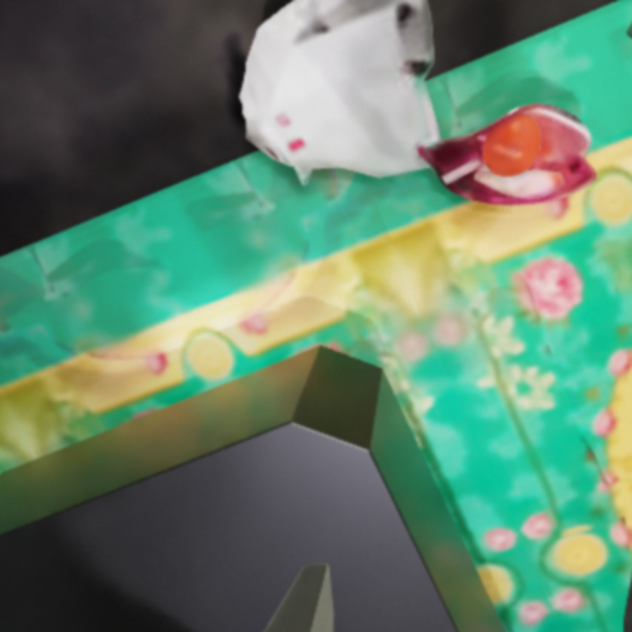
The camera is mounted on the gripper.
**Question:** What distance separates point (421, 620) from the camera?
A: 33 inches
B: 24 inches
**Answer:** A

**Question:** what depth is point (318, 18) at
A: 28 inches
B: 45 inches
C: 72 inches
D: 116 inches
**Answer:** A

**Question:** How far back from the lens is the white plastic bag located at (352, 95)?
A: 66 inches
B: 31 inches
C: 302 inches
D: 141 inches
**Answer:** B

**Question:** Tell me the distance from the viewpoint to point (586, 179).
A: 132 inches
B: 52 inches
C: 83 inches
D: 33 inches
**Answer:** D

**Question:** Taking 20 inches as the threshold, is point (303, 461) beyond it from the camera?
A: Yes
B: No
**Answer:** A

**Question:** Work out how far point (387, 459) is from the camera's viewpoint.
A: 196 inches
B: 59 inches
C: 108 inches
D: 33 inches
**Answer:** D

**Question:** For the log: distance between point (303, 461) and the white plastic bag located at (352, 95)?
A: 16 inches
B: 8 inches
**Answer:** A

